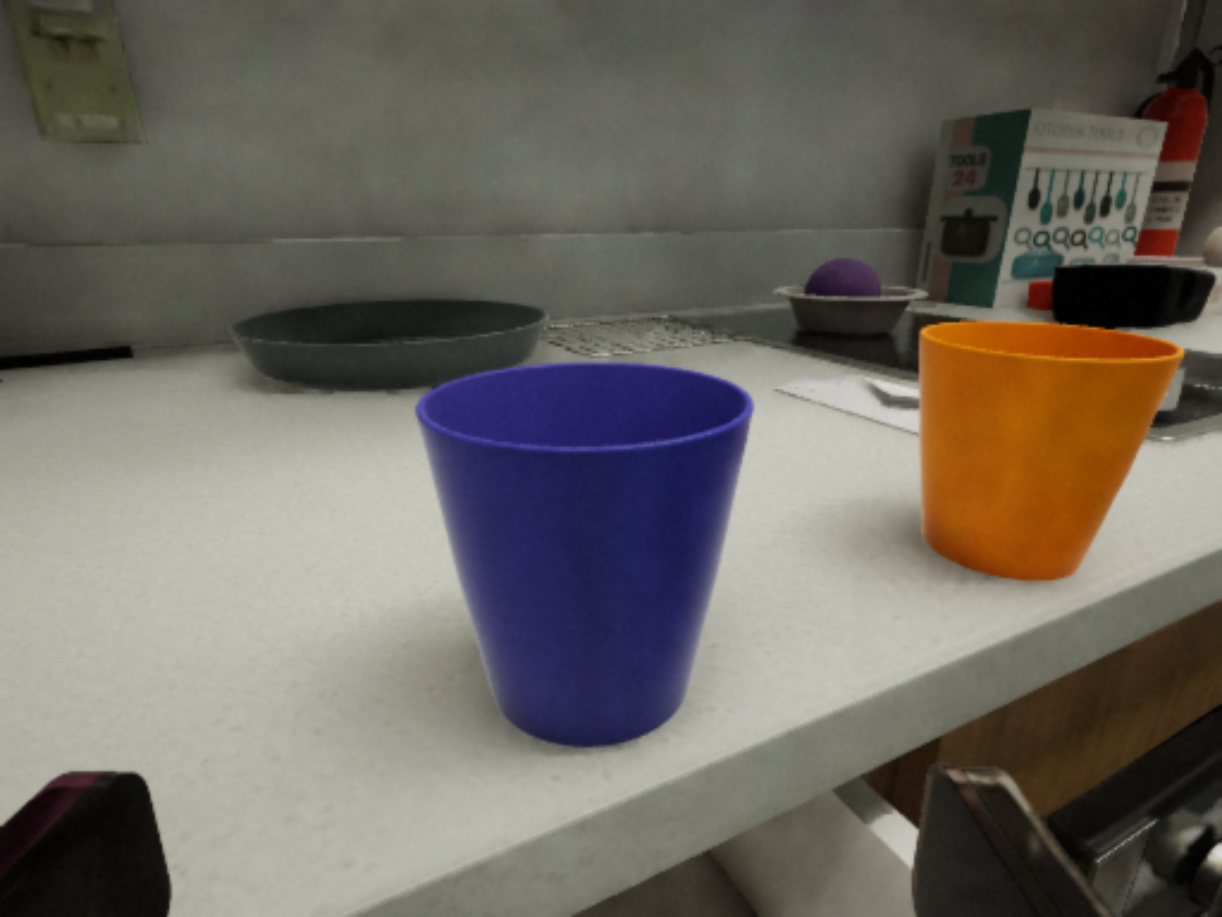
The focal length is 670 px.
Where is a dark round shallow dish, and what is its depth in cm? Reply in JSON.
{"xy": [359, 330], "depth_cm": 66.0}
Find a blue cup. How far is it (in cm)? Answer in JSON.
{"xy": [590, 500], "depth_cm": 12.4}
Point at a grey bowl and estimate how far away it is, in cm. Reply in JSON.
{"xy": [860, 311], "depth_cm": 63.8}
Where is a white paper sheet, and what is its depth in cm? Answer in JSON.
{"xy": [898, 404], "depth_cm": 43.1}
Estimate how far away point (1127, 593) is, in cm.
22.5
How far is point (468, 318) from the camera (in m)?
0.676
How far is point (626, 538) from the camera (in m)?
0.129
